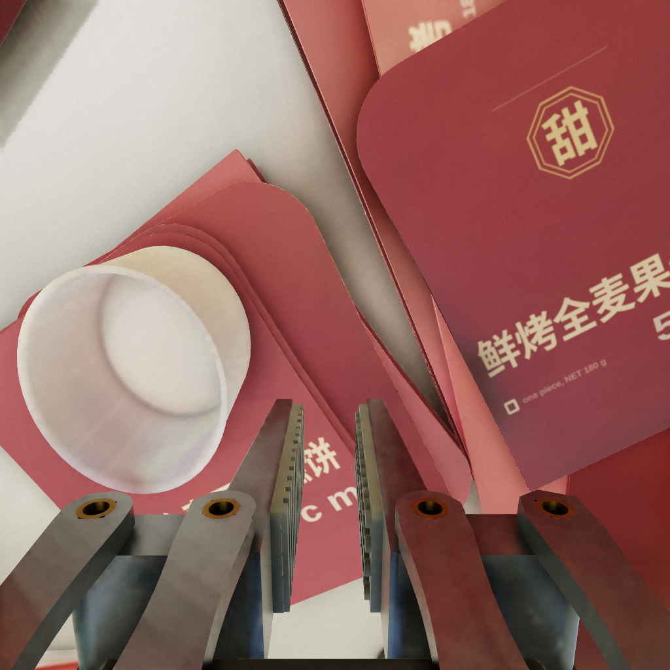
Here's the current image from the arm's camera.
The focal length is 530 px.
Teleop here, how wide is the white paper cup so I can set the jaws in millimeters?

86 mm

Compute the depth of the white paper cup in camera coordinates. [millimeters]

244 mm

